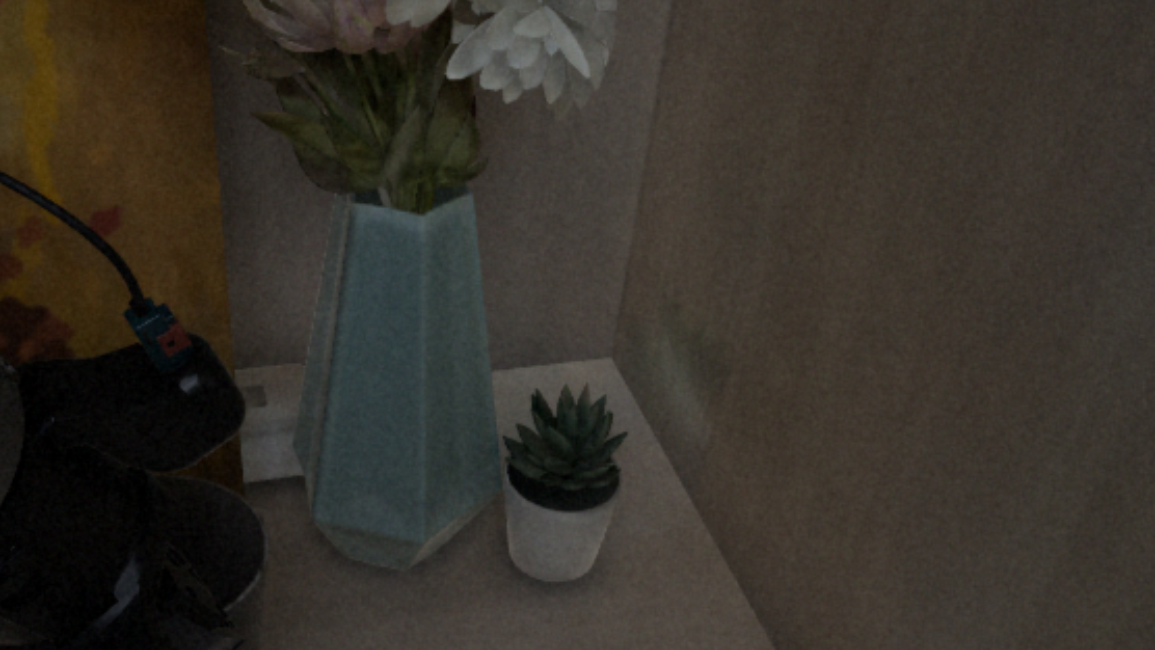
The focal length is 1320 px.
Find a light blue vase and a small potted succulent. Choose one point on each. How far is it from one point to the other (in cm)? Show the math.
Light blue vase: at (410, 484), depth ≈ 61.2 cm
Small potted succulent: at (553, 474), depth ≈ 64.8 cm
Difference across the image ≈ 6.7 cm
Depth difference = 64.8 − 61.2 = 3.6 cm
Total distance = √(difference across the image² + depth difference²) = √(6.7² + 3.6²) = 7.6 cm
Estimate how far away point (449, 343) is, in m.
0.589
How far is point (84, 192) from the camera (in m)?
0.565
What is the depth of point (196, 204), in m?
0.582
